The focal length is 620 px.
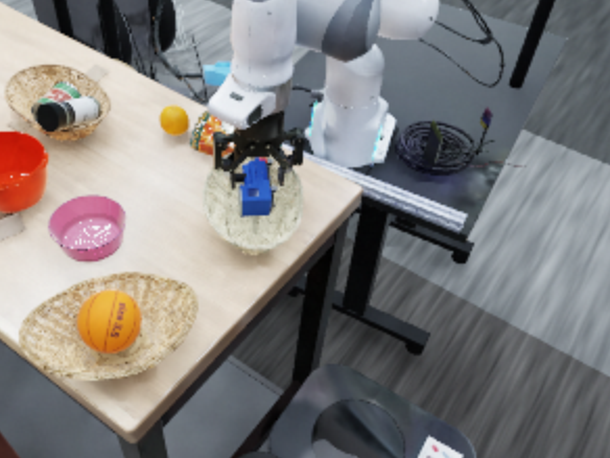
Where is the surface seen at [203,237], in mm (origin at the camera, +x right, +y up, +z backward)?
(-169, -15, -1014)

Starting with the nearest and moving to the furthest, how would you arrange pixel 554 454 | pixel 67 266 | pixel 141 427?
pixel 141 427
pixel 67 266
pixel 554 454

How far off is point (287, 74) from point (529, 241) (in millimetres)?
1890

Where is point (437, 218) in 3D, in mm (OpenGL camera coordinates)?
(261, 19, -1238)

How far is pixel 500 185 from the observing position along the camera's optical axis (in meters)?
2.71

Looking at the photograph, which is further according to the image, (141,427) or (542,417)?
(542,417)

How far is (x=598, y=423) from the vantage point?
76.98 inches

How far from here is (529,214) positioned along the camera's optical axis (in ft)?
8.53

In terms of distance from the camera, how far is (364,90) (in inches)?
46.95

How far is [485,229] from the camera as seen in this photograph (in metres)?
2.52

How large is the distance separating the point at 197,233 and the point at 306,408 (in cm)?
51.5

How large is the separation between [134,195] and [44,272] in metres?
0.21

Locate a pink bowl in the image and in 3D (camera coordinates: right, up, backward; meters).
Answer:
[92, 218], at (-0.354, 0.017, -1.011)

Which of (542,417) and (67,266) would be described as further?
(542,417)

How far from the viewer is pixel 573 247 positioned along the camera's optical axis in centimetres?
248.6

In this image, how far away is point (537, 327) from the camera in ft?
7.21

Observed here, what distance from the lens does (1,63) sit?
1.30 metres

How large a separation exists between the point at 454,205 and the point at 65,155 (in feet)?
2.52
